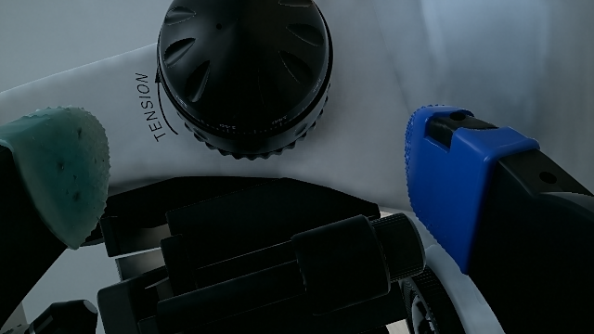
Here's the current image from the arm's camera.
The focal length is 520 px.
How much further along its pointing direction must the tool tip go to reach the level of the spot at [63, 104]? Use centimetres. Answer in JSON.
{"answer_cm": 6.6}

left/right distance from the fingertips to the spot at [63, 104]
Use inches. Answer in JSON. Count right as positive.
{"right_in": -3.0}

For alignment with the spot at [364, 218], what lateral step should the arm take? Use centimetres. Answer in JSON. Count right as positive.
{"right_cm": 3.0}

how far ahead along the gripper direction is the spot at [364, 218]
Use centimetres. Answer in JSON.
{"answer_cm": 0.9}

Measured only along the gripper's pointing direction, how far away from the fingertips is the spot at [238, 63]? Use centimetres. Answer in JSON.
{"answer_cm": 1.4}

